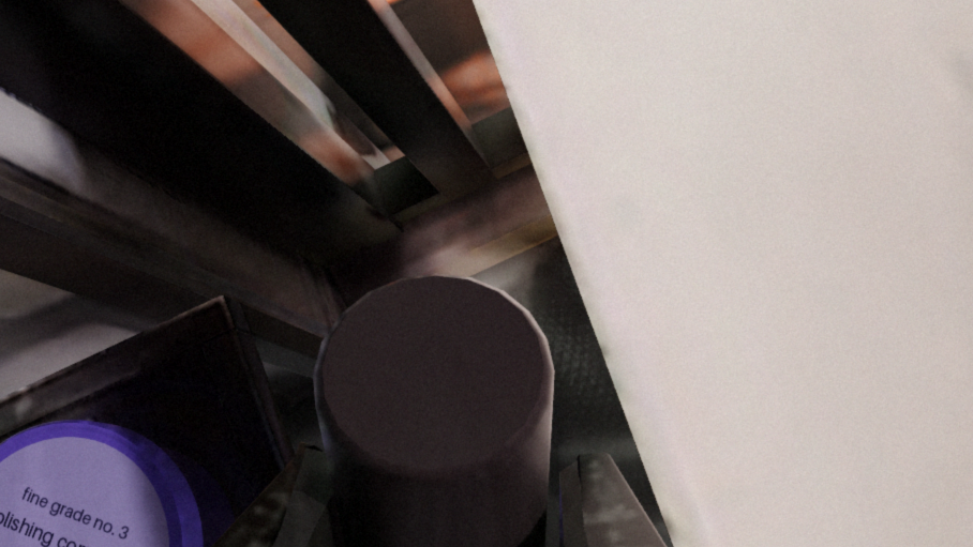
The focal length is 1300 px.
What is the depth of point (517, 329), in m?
0.099
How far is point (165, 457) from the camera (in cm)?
47.3
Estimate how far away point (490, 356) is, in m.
0.097
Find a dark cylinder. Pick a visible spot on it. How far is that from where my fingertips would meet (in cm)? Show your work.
Where the fingertips would meet: pixel (447, 443), depth ≈ 11.7 cm
Dark cylinder: pixel (446, 415), depth ≈ 9.4 cm
Ahead = object depth - fingertip depth = 9.4 - 11.7 = -2.3 cm
Right of the fingertips ≈ 0.1 cm
Down from the fingertips ≈ -0.8 cm
Straight-line distance = √(ahead² + right² + down²) = √((-2.3)² + 0.1² + (-0.8)²) = 2.4 cm
